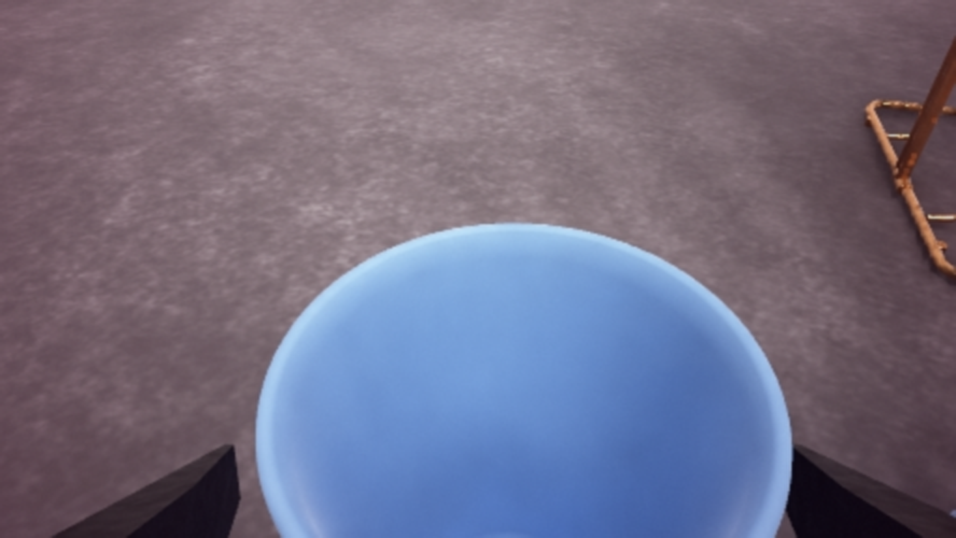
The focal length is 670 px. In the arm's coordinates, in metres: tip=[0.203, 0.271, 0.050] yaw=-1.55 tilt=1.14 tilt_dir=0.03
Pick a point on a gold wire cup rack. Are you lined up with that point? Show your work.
Gold wire cup rack: at (902, 185)
Going straight down, the gripper lands: below the image
Gap right in the image ≈ 0.189 m
Gap up in the image ≈ 0.200 m
Image right, in the arm's axes = (cos(yaw), sin(yaw)) = (cos(-1.55), sin(-1.55)) = (0.021, -1.000)
Image up, in the arm's axes = (-sin(yaw), cos(yaw)) = (1.000, 0.021)
Move = gap right · image right + gap up · image up = 0.189 · (0.021, -1.000) + 0.200 · (1.000, 0.021) = (0.204, -0.185) m
Target = tip + move = (0.203, 0.271) + (0.204, -0.185) = (0.407, 0.086) m
Length of the move = √(0.204² + (-0.185)²) = 0.275 m
Lined up (within 0.02 m)? 0.275 ≥ 0.02, so no
